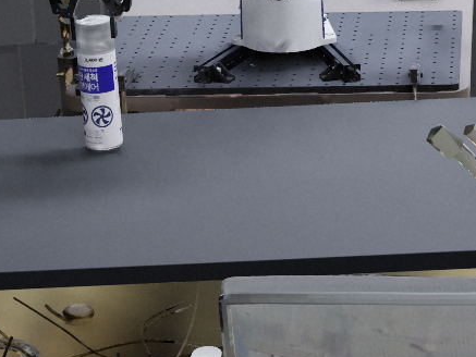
1. What size is the spray can near <101, 127> along its longest edge? Tell me briefly.
0.16 metres end to end.
2. what is distance of the spray can near <101, 127> to the camera
Tell me briefly.
Approximately 3.47 metres.
3. Can you estimate how wide the spray can near <101, 127> actually is? Tell me briefly.
Around 0.06 metres, I'd say.
